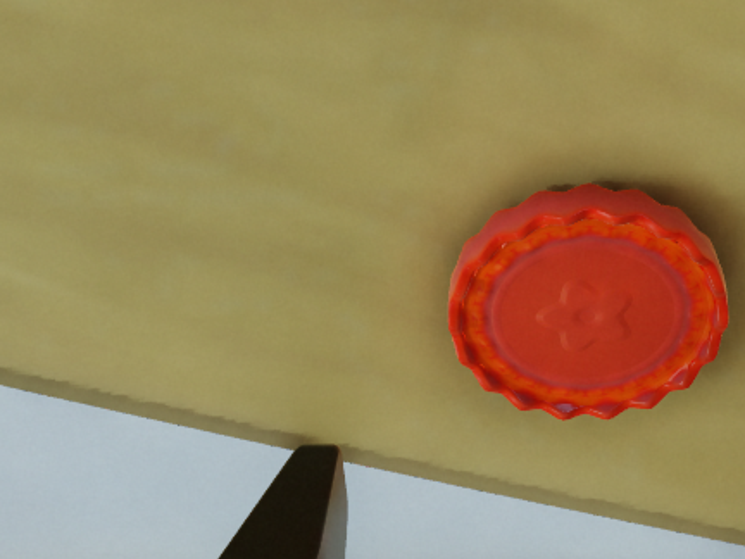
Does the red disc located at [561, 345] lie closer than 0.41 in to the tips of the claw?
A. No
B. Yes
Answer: A. No
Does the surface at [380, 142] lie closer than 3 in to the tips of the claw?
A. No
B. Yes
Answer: B. Yes
